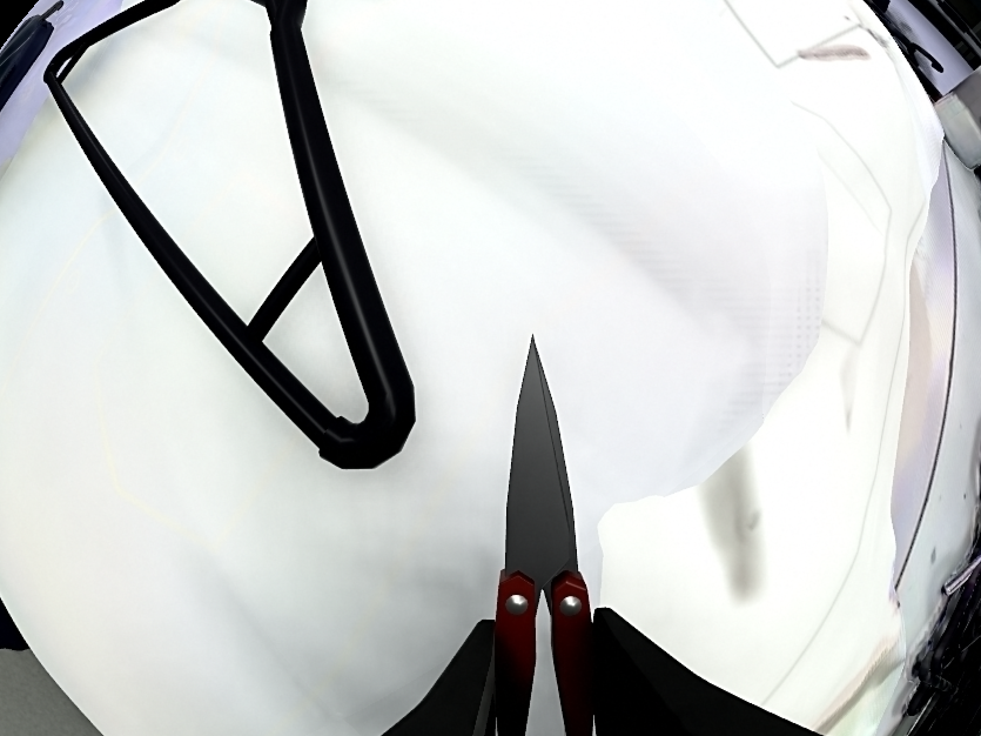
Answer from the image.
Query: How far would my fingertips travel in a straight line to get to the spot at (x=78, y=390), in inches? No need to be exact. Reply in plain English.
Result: The spot at (x=78, y=390) sits 9 inches from the gripper's fingertips.
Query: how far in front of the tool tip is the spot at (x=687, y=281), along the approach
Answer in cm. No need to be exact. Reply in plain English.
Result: In the pointing direction, the distance still to close between the jaws and the spot at (x=687, y=281) is 6 centimetres.
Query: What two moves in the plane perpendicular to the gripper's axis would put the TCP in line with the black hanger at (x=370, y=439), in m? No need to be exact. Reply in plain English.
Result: To line the gripper up with the black hanger at (x=370, y=439) in its own frame, it should move 0.04 metres left and 0.03 metres up.
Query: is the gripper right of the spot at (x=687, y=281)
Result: No.
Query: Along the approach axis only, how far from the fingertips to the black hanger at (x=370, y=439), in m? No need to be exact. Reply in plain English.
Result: The approach depth from the fingertips to the black hanger at (x=370, y=439) is about 0.03 metres.
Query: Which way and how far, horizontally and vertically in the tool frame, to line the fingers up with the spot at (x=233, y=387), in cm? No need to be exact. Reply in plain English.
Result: To center the spot at (x=233, y=387) on the tool axis, the gripper moves 10 centimetres left and 4 centimetres up.
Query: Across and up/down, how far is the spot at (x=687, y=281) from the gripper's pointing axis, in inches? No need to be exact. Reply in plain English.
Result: The sideways and vertical offset from the gripper's axis to the spot at (x=687, y=281) is 2 inches right and 3 inches up.
